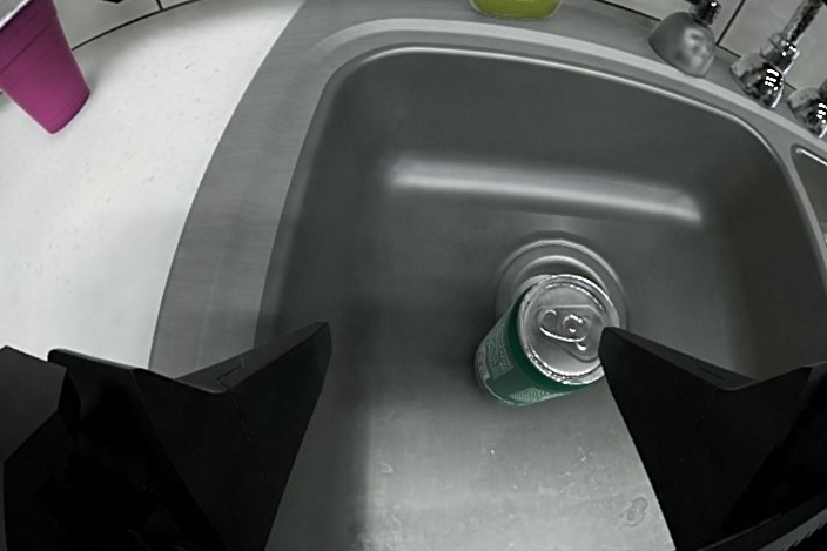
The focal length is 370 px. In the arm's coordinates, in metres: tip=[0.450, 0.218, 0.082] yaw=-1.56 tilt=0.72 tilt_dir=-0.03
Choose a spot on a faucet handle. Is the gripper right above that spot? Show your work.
Faucet handle: at (703, 1)
Spot straight below the gripper: (442, 386)
Gap right in the picture ≈ 0.180 m
Gap up in the picture ≈ 0.234 m
Picture right, in the arm's axes = (cos(yaw), sin(yaw)) = (cos(-1.56), sin(-1.56)) = (0.011, -1.000)
Picture up, in the arm's axes = (-sin(yaw), cos(yaw)) = (1.000, 0.011)
Move = gap right × picture right + gap up × picture up = 0.180 × (0.011, -1.000) + 0.234 × (1.000, 0.011) = (0.236, -0.177) m
Goal = tip + move = (0.450, 0.218) + (0.236, -0.177) = (0.686, 0.041) m
Distance to move = √(0.236² + (-0.177)²) = 0.295 m
Lined up (within 0.02 m)? 0.295 ≥ 0.02, so no
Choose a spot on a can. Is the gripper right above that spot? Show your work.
Can: at (526, 361)
Spot straight below the gripper: (442, 386)
Gap right in the picture ≈ 0.032 m
Gap up in the picture ≈ 0.002 m
Picture right, in the arm's axes = (cos(yaw), sin(yaw)) = (cos(-1.56), sin(-1.56)) = (0.011, -1.000)
Picture up, in the arm's axes = (-sin(yaw), cos(yaw)) = (1.000, 0.011)
Move = gap right × picture right + gap up × picture up = 0.032 × (0.011, -1.000) + 0.002 × (1.000, 0.011) = (0.002, -0.032) m
Goal = tip + move = (0.450, 0.218) + (0.002, -0.032) = (0.452, 0.186) m
Distance to move = √(0.002² + (-0.032)²) = 0.032 m
Lined up (within 0.02 m)? 0.032 ≥ 0.02, so no
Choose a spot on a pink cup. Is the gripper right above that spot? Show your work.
Pink cup: at (72, 107)
Spot straight below the gripper: (442, 386)
Gap right in the picture ≈ -0.320 m
Gap up in the picture ≈ 0.165 m
Picture right, in the arm's axes = (cos(yaw), sin(yaw)) = (cos(-1.56), sin(-1.56)) = (0.011, -1.000)
Picture up, in the arm's axes = (-sin(yaw), cos(yaw)) = (1.000, 0.011)
Move = gap right × picture right + gap up × picture up = -0.320 × (0.011, -1.000) + 0.165 × (1.000, 0.011) = (0.161, 0.322) m
Goal = tip + move = (0.450, 0.218) + (0.161, 0.322) = (0.611, 0.540) m
Distance to move = √(0.161² + 0.322²) = 0.360 m
Lined up (within 0.02 m)? 0.360 ≥ 0.02, so no
